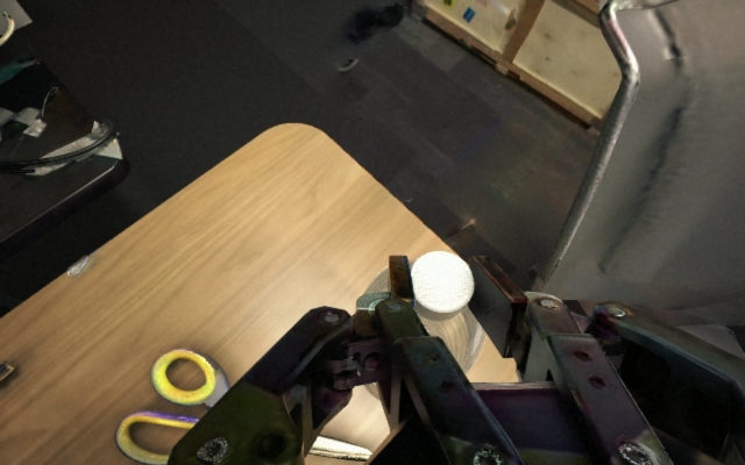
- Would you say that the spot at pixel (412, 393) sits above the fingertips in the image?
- No.
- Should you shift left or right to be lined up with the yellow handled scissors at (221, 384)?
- Left.
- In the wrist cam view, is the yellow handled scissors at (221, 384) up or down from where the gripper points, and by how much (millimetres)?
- Down by 161mm.
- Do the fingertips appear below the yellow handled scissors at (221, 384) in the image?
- No.
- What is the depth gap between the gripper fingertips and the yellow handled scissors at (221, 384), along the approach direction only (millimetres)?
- 134mm.
